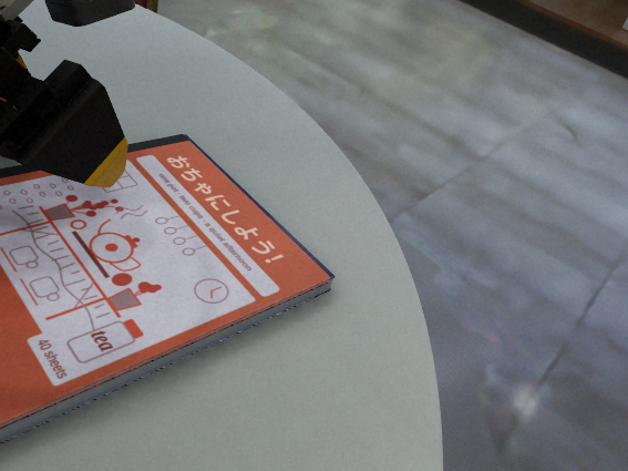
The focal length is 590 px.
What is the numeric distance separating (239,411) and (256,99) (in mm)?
352

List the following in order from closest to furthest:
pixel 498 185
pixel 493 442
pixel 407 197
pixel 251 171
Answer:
pixel 251 171
pixel 493 442
pixel 407 197
pixel 498 185

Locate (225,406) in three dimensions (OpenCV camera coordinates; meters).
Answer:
(-0.046, 0.089, 0.309)

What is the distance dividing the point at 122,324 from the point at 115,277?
0.035 meters

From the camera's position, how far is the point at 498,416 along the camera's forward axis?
131.4 centimetres

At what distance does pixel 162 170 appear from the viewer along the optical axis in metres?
0.428

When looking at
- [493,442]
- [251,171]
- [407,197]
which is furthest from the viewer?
[407,197]

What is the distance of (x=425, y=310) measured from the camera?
152.6 cm

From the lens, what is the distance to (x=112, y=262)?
1.139 ft

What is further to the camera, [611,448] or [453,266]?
[453,266]

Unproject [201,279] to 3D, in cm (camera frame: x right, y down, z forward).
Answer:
(-6.7, 2.6, 35.3)

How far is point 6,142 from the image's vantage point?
30.4 centimetres

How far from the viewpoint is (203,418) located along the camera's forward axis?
0.985ft

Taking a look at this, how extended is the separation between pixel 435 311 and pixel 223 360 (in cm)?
126.2

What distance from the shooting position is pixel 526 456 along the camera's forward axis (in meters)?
1.248

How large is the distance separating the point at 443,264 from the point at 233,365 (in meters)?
1.430

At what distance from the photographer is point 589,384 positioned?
146.3 centimetres

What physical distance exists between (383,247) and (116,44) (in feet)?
1.163

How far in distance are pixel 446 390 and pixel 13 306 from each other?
1.167 meters

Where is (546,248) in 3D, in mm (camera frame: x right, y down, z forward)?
(744, 42, 1894)

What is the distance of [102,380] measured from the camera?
288mm

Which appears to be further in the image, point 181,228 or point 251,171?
point 251,171

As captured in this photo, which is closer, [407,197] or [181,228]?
[181,228]
